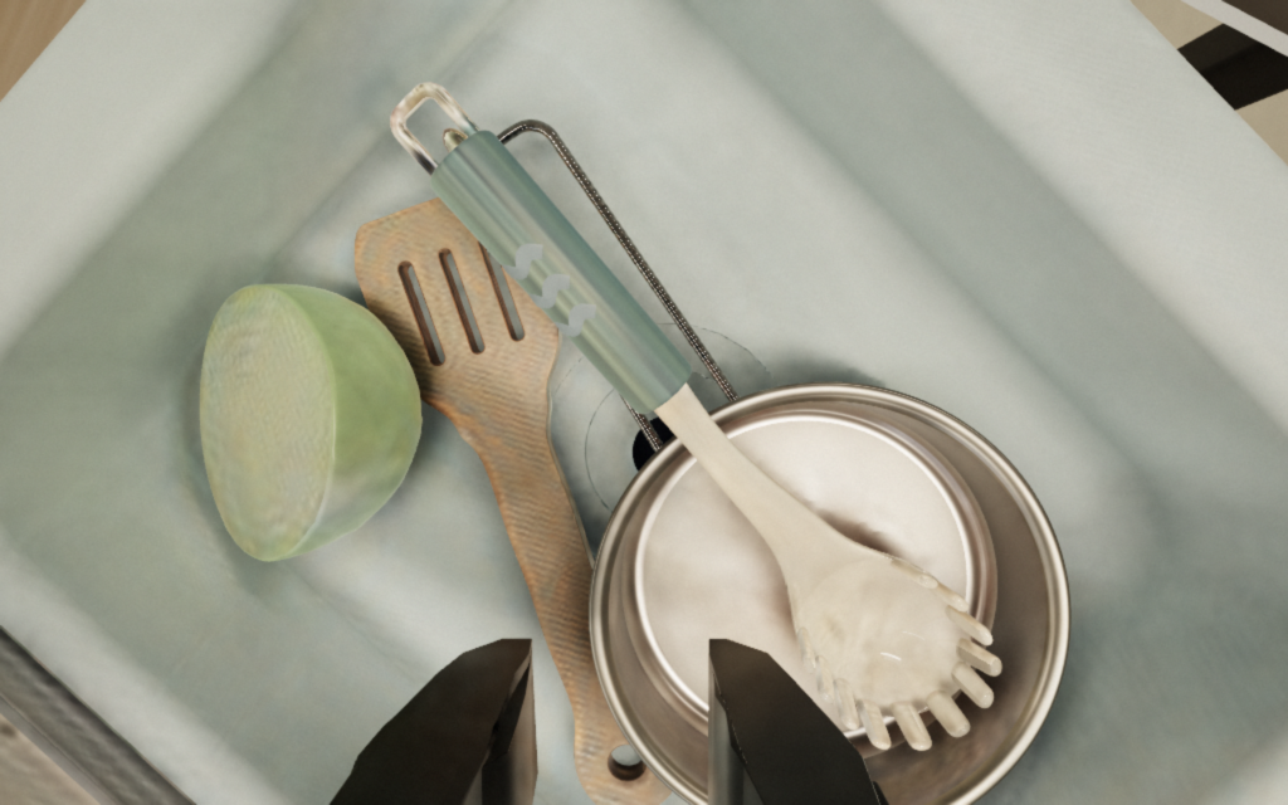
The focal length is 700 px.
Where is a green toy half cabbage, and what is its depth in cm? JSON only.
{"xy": [325, 430], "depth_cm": 13.1}
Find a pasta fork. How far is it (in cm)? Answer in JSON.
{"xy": [921, 628], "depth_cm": 16.5}
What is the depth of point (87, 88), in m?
0.112
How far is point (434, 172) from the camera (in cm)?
12.1
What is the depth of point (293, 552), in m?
0.139
